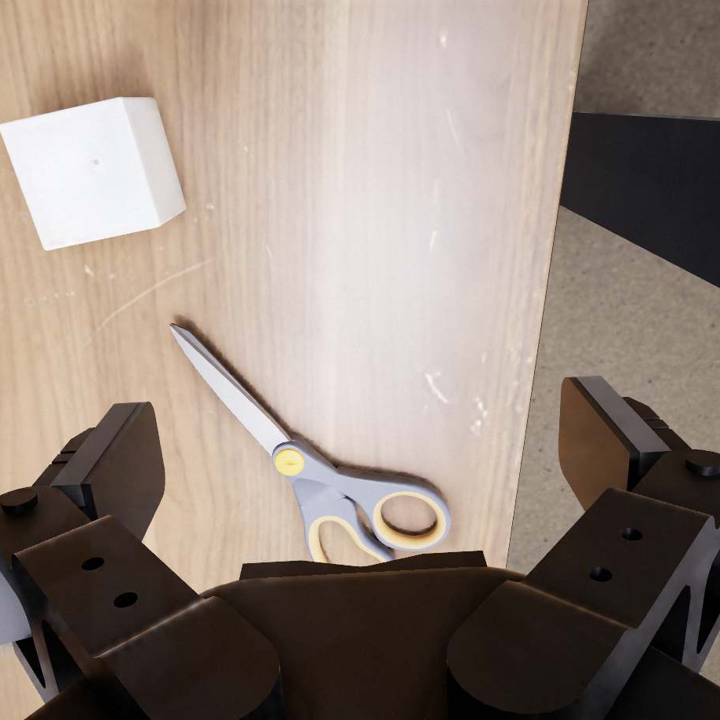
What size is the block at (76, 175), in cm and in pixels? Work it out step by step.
Actual size ≈ 7.0 cm
Opposite edges: (21, 188), (171, 154)
Size in pixels = √((171 - 21)² + (188 - 154)²) = 154 px
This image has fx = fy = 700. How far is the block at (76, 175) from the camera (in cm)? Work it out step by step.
Depth = focal length · actual size / size in pixels = 700 · 7.0 / 154 = 31.8 cm
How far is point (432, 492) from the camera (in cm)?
40.5
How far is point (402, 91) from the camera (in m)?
0.335
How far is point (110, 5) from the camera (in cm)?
32.2
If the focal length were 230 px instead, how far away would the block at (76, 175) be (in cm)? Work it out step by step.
Depth = focal length · actual size / size in pixels = 230 · 7.0 / 154 = 10.5 cm
